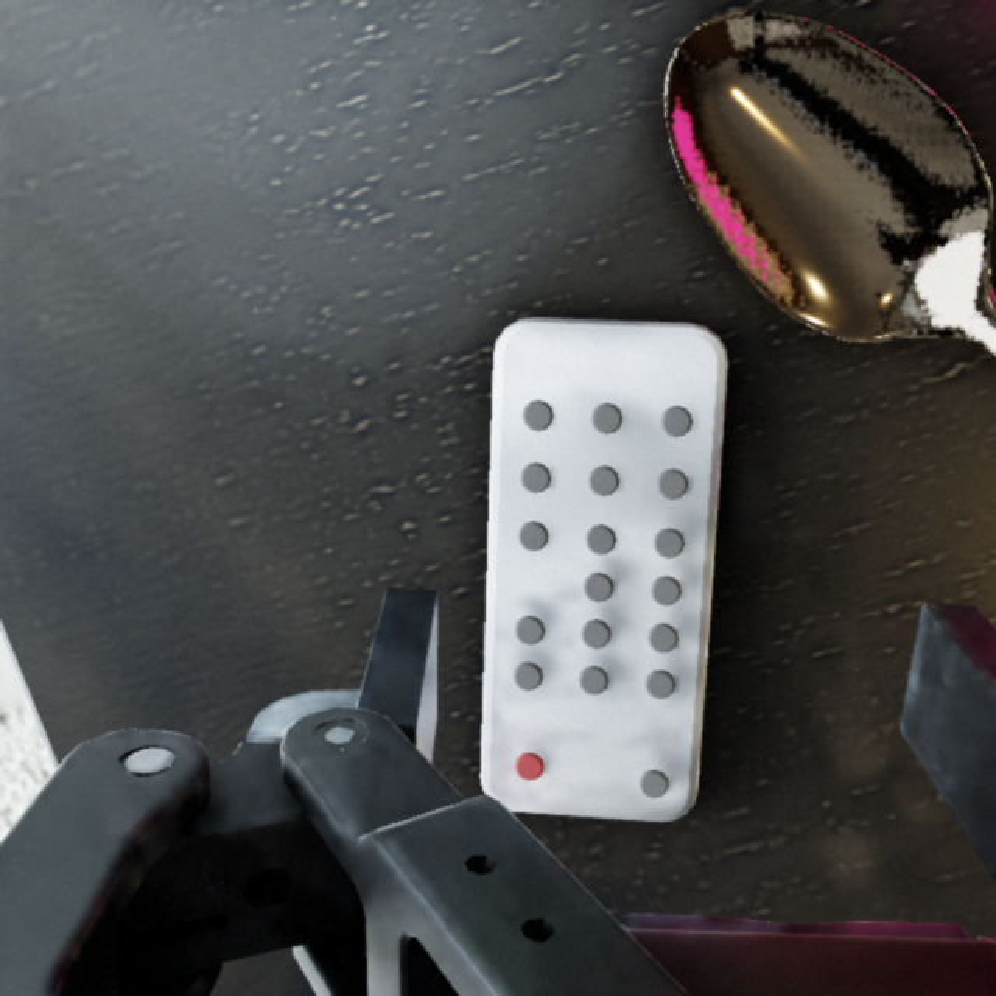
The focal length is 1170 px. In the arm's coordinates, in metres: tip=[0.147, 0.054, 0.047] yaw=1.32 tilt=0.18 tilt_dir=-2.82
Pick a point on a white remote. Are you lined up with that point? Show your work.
White remote: pixel (564, 509)
Spot straight below the gripper: (650, 555)
Offset right in the picture ≈ -0.018 m
Offset up in the picture ≈ 0.008 m
Picture right, in the arm's axes = (cos(yaw), sin(yaw)) = (cos(1.32), sin(1.32)) = (0.248, 0.969)
Picture up, in the arm's axes = (-sin(yaw), cos(yaw)) = (-0.969, 0.248)
Move = offset right × picture right + offset up × picture up = -0.018 × (0.248, 0.969) + 0.008 × (-0.969, 0.248) = (-0.012, -0.015) m
Goal = tip + move = (0.147, 0.054) + (-0.012, -0.015) = (0.135, 0.039) m
Distance to move = √((-0.012)² + (-0.015)²) = 0.019 m
Lined up (within 0.02 m)? 0.019 < 0.02, so yes
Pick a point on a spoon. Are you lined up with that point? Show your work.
Spoon: pixel (848, 224)
Spot straight below the gripper: (650, 555)
Offset right in the picture ≈ 0.034 m
Offset up in the picture ≈ 0.062 m
Picture right, in the arm's axes = (cos(yaw), sin(yaw)) = (cos(1.32), sin(1.32)) = (0.248, 0.969)
Picture up, in the arm's axes = (-sin(yaw), cos(yaw)) = (-0.969, 0.248)
Move = offset right × picture right + offset up × picture up = 0.034 × (0.248, 0.969) + 0.062 × (-0.969, 0.248) = (-0.052, 0.048) m
Goal = tip + move = (0.147, 0.054) + (-0.052, 0.048) = (0.095, 0.102) m
Distance to move = √((-0.052)² + 0.048²) = 0.071 m
Lined up (within 0.02 m)? 0.071 ≥ 0.02, so no
